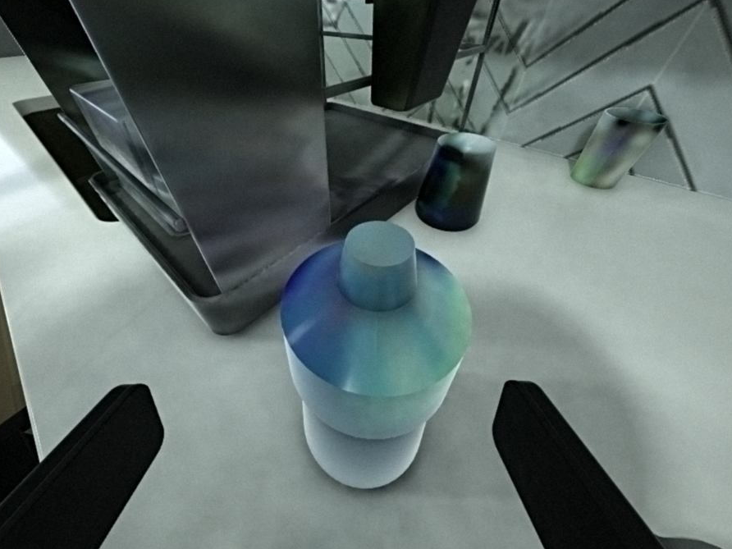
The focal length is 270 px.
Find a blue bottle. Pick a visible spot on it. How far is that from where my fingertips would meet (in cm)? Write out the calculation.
Where the fingertips would meet: pixel (328, 370), depth ≈ 8.1 cm
Blue bottle: pixel (368, 339), depth ≈ 7.1 cm
Ahead = object depth - fingertip depth = 7.1 - 8.1 = -1.0 cm
Right of the fingertips ≈ 1.1 cm
Down from the fingertips ≈ -1.2 cm
Distance = √(ahead² + right² + down²) = √((-1.0)² + 1.1² + (-1.2)²) = 1.9 cm
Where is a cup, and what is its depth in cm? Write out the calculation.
Location: (632, 137)
Edges: (595, 128), (635, 161)
Size in pixels = √((635 - 595)² + (161 - 128)²) = 52 px
True size ≈ 6.3 cm
Depth = focal length · true size / size in pixels = 270 · 6.3 / 52 = 32.7 cm
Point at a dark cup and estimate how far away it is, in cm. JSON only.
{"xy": [469, 155], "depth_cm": 25.3}
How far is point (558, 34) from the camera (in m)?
0.37
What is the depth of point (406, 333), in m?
0.07
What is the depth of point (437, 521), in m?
0.14
